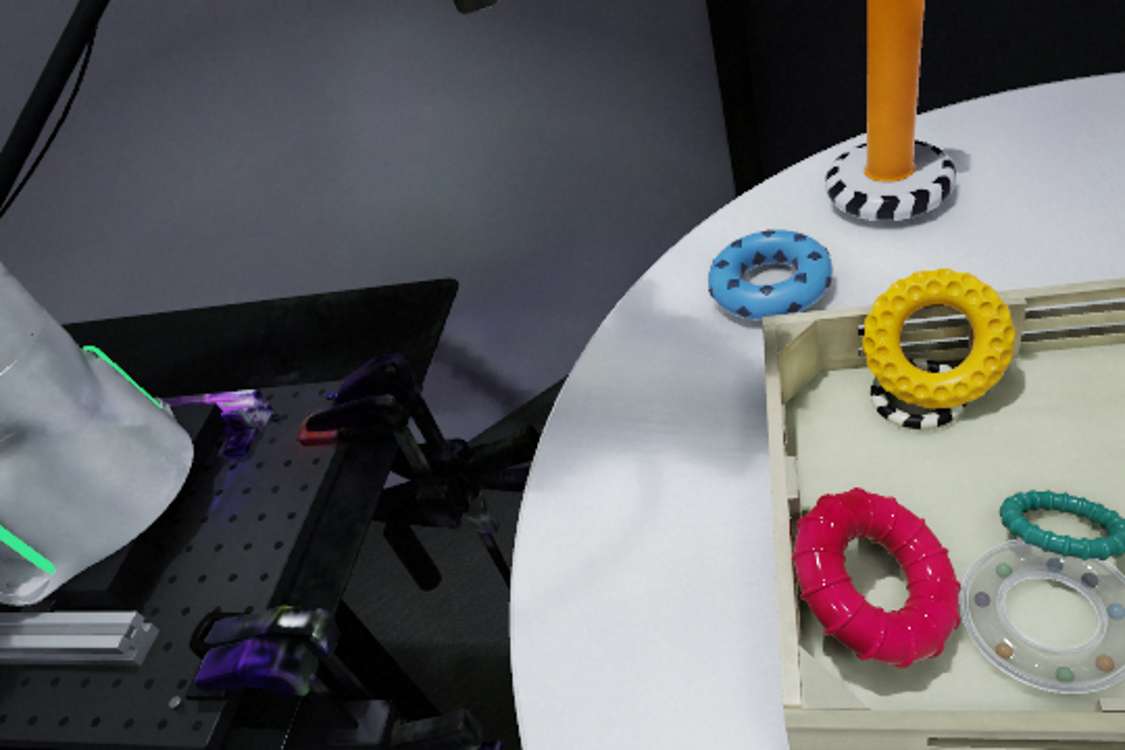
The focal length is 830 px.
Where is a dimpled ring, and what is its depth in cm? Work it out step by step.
Position in the image: (969, 288)
Opposite edges: (938, 269), (938, 407)
Size in the image = 407 − 269 = 138 px
True size ≈ 8.7 cm
Distance = focal length × true size / size in the image = 830 × 8.7 / 138 = 52.3 cm
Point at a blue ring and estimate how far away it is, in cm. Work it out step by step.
Position in the image: (817, 267)
Opposite edges: (708, 286), (831, 261)
Size in the image = √((831 − 708)² + (286 − 261)²) = 126 px
True size ≈ 9.5 cm
Distance = focal length × true size / size in the image = 830 × 9.5 / 126 = 62.6 cm
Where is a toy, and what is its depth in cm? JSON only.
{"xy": [926, 176], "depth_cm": 67.9}
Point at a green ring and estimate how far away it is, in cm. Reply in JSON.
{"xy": [1117, 546], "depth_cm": 41.6}
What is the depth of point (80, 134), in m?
1.37
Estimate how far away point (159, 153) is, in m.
1.45
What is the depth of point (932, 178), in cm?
67.5
